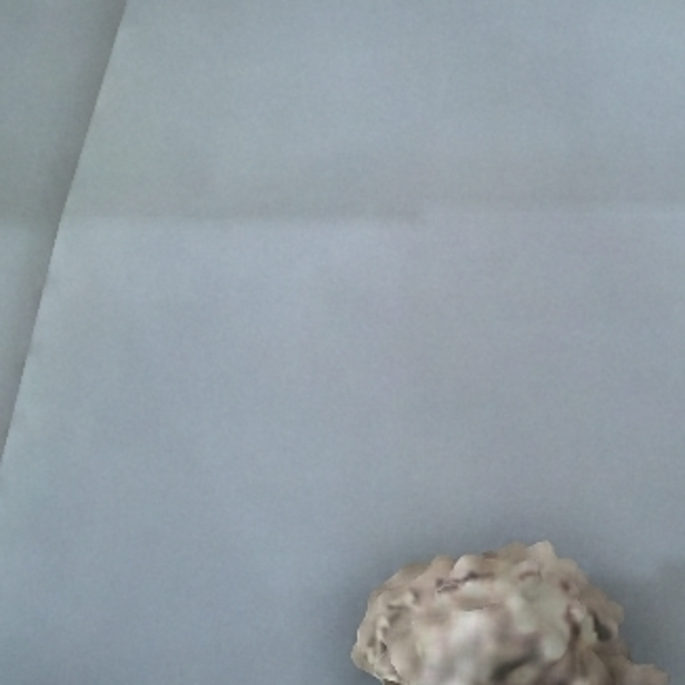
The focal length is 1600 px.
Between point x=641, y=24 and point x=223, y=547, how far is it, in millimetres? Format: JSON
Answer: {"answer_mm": 83}
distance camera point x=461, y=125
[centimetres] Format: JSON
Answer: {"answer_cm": 17.1}
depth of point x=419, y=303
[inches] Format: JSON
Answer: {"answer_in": 6.1}
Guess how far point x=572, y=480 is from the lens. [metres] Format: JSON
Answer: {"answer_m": 0.140}
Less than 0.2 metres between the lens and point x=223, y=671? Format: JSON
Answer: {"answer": true}
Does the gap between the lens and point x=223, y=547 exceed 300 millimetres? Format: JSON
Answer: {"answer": false}
